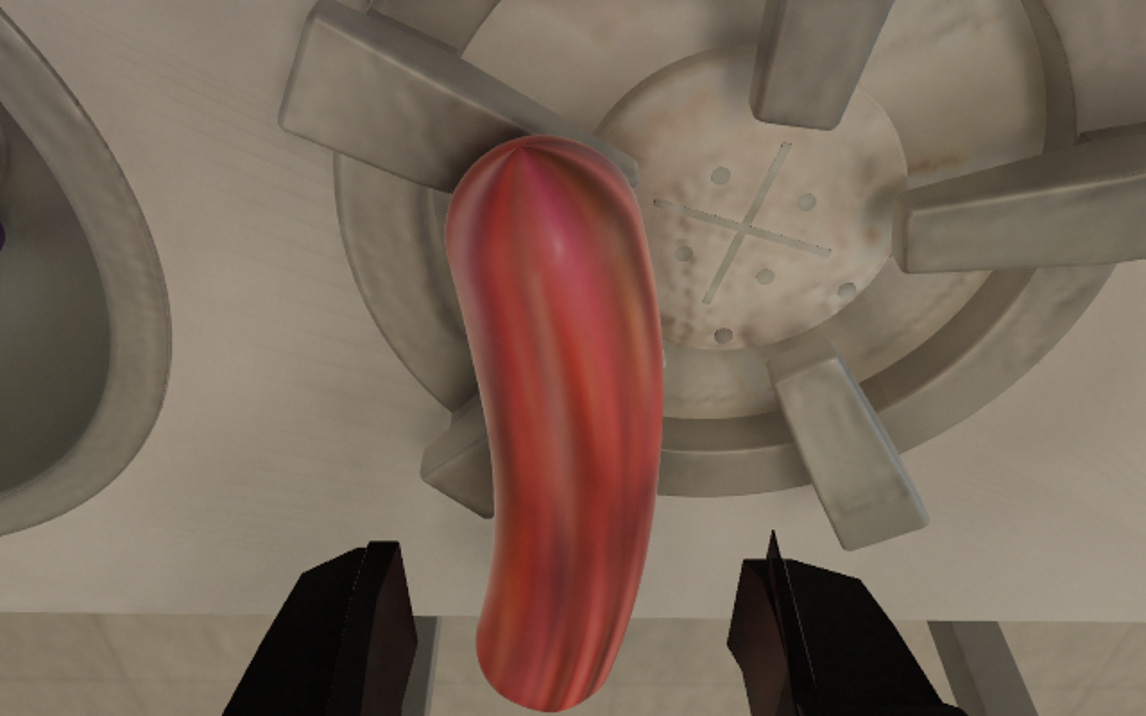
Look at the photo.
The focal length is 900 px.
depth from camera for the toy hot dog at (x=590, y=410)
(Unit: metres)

Roughly 0.116 m

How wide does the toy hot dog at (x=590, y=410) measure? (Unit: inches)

Roughly 1.0 in

